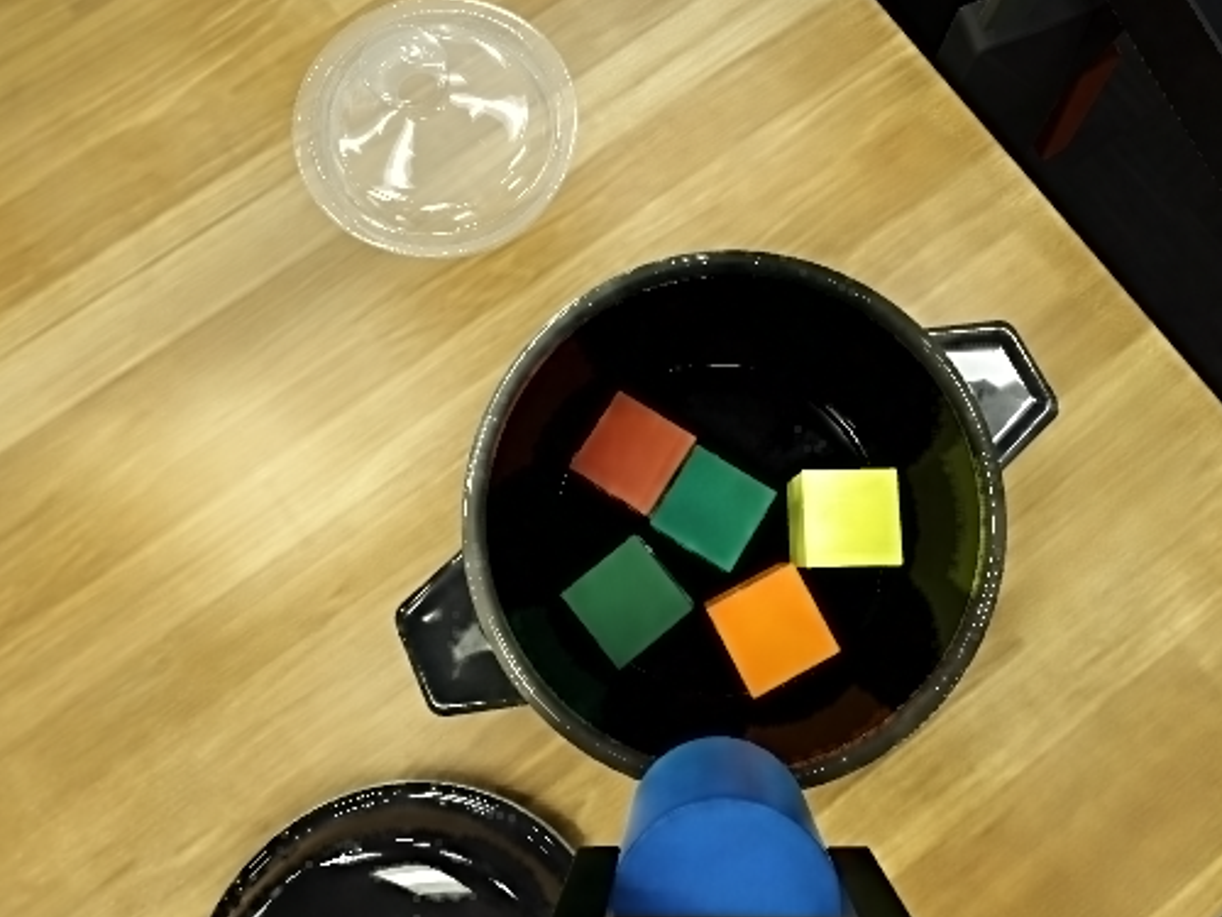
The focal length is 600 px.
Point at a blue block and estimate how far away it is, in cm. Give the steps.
Position in the image: (753, 854)
Opposite edges: (626, 828), (816, 828)
Size in pixels = 816 - 626 = 190 px
Actual size ≈ 3.1 cm
Distance from the camera = focal length * actual size / size in pixels = 600 * 3.1 / 190 = 9.8 cm
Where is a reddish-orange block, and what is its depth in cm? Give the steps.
Position in the image: (634, 458)
Opposite edges: (608, 494), (659, 413)
Size in pixels = sqrt((659 - 608)^2 + (494 - 413)^2) = 96 px
Actual size ≈ 2.6 cm
Distance from the camera = focal length * actual size / size in pixels = 600 * 2.6 / 96 = 16.2 cm
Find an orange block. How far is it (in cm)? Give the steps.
Position in the image: (766, 619)
Opposite edges: (745, 579), (796, 674)
Size in pixels = sqrt((796 - 745)^2 + (674 - 579)^2) = 108 px
Actual size ≈ 2.8 cm
Distance from the camera = focal length * actual size / size in pixels = 600 * 2.8 / 108 = 15.6 cm
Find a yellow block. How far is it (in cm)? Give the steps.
Position in the image: (829, 522)
Opposite edges: (789, 518), (899, 518)
Size in pixels = 899 - 789 = 110 px
Actual size ≈ 3.0 cm
Distance from the camera = focal length * actual size / size in pixels = 600 * 3.0 / 110 = 16.4 cm
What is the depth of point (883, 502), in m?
0.161
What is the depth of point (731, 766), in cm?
10.4
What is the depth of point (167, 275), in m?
0.201
